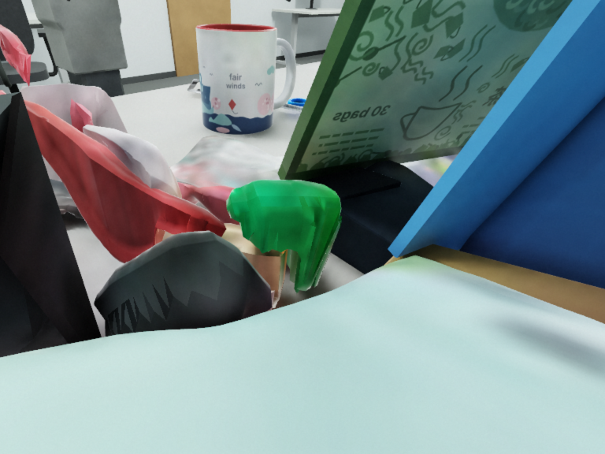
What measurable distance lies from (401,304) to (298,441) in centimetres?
5.1

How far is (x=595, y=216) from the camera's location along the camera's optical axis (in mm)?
119

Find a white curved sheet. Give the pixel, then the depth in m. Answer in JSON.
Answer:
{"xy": [128, 151], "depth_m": 0.139}

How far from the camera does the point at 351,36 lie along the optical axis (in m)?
0.123

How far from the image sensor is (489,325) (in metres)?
0.075

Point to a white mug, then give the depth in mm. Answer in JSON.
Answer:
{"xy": [242, 91], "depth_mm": 320}

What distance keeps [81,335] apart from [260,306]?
58mm

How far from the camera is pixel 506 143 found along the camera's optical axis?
102 mm

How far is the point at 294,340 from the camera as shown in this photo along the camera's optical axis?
2.77 inches

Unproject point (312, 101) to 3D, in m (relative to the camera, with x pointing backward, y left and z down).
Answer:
(-0.149, -0.004, -0.057)

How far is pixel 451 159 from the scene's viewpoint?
10.28 inches

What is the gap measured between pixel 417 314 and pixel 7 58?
0.798ft

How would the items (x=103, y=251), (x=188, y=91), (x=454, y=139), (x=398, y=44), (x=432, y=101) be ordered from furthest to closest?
1. (x=188, y=91)
2. (x=454, y=139)
3. (x=432, y=101)
4. (x=103, y=251)
5. (x=398, y=44)

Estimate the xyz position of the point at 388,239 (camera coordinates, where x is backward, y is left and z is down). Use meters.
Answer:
(-0.168, -0.042, 0.006)

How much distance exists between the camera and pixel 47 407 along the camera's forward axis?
0.043 metres

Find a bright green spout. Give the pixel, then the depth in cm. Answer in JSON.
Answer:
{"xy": [313, 232], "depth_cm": 12.9}

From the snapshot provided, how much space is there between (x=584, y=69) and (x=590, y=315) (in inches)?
2.51

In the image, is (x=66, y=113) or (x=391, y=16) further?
(x=66, y=113)

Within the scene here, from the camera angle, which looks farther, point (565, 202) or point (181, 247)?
point (565, 202)

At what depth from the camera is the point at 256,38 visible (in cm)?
30.0
